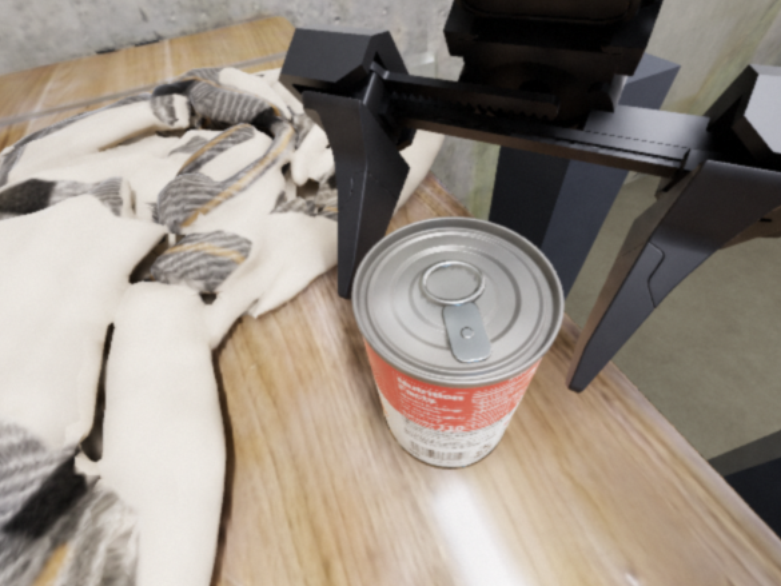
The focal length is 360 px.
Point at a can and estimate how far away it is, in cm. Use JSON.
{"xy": [449, 393], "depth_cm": 10.1}
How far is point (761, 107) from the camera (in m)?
0.086
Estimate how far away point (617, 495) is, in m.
0.161
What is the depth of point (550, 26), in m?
0.107
